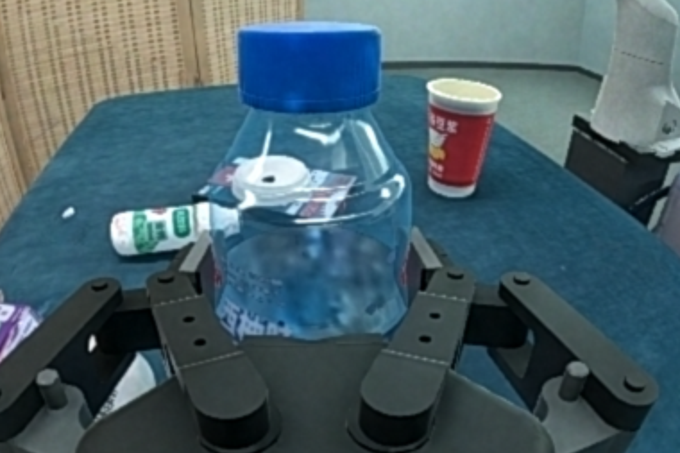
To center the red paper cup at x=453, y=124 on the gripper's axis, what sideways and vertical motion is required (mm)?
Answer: right by 144 millimetres / up by 17 millimetres
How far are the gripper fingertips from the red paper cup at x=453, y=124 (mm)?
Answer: 296 millimetres
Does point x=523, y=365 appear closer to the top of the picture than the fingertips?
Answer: no
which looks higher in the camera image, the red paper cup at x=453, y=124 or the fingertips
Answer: the red paper cup at x=453, y=124
